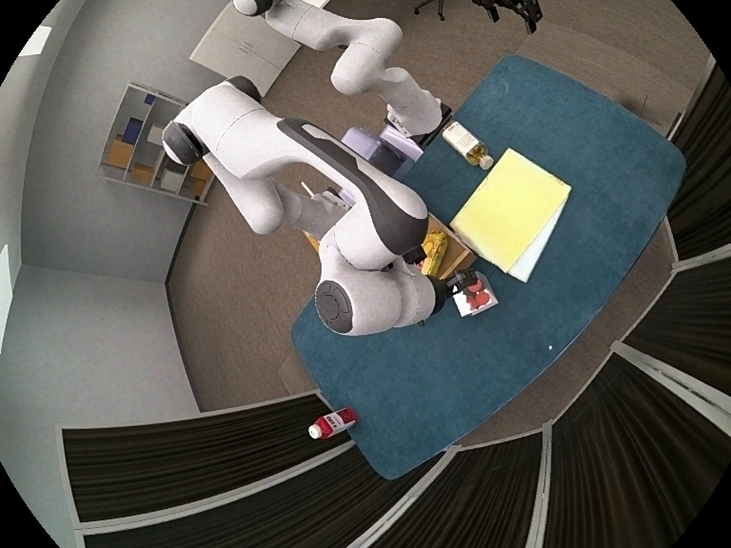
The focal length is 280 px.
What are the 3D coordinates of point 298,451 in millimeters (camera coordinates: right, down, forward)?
(-367, 970, 1308)

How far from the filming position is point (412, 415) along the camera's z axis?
2.538ft

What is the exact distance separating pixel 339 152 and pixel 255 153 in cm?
11.8

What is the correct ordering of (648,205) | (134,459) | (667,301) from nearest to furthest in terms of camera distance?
1. (648,205)
2. (667,301)
3. (134,459)

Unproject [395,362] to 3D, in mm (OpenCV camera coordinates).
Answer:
(92, 272, 832)

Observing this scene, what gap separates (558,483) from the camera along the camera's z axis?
0.54 m

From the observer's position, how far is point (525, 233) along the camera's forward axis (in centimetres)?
64.6

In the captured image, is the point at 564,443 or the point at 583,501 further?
the point at 564,443

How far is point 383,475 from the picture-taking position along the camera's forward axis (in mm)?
795

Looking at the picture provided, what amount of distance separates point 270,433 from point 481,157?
1.61 m

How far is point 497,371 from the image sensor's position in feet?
2.15

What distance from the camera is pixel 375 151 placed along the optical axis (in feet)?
3.13

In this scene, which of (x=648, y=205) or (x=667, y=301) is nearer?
(x=648, y=205)

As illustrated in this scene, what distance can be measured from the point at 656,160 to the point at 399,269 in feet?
2.58

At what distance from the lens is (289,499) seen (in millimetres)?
894

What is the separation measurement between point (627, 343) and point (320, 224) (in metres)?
1.33

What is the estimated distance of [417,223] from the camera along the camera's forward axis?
13.31 inches
